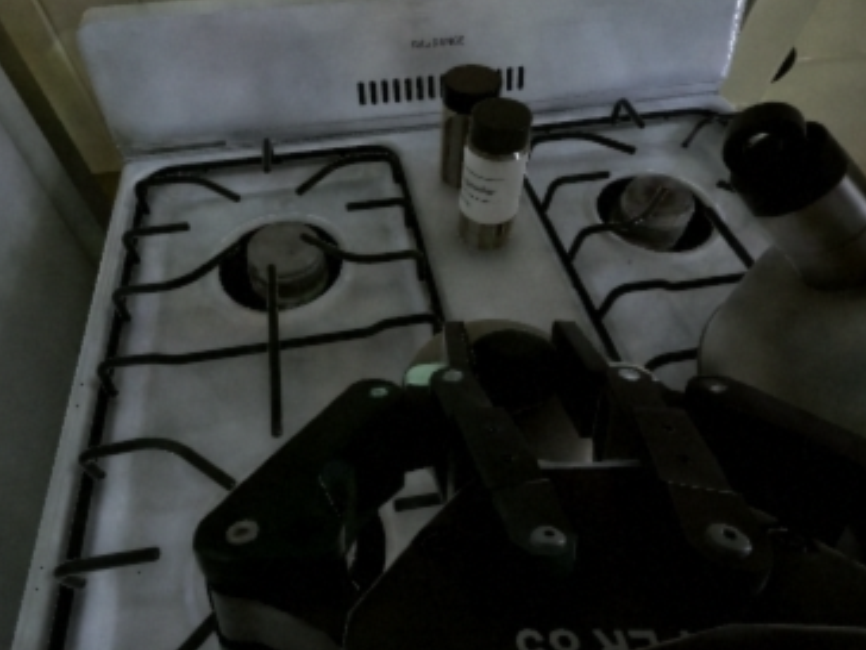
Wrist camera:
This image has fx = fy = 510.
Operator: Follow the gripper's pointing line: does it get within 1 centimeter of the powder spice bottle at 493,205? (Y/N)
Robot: N
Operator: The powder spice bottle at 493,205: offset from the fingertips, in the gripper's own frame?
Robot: 2.8 centimeters right / 1.3 centimeters up / 20.7 centimeters forward
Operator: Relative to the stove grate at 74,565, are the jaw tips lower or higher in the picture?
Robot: Higher
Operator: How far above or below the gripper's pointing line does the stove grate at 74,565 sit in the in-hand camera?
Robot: 12.3 centimeters down
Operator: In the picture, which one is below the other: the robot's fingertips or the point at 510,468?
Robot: The point at 510,468
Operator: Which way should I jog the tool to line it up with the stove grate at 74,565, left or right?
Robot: Left
